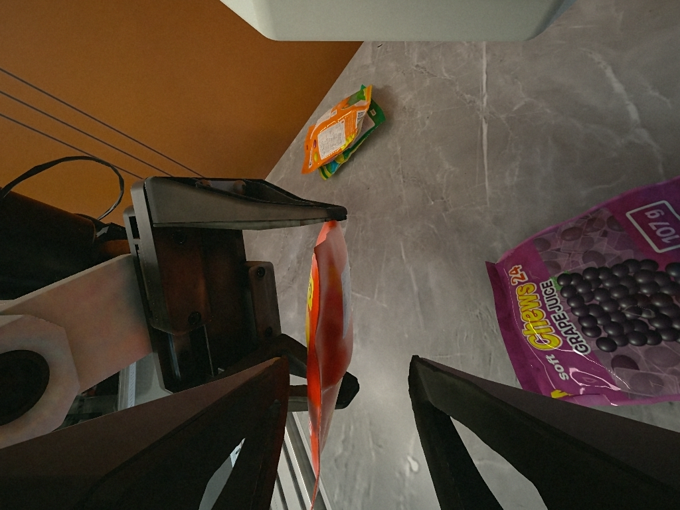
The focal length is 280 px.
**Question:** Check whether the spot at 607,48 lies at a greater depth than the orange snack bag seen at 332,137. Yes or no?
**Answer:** No

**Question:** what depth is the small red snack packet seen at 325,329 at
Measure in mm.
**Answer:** It's 79 millimetres away.

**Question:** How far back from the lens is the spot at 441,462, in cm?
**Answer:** Close to 7.2 centimetres.

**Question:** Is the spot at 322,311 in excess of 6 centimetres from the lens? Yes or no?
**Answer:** Yes

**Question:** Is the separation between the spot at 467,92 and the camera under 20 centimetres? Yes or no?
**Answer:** No

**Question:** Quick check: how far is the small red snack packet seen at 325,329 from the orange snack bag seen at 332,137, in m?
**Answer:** Close to 0.454 metres.

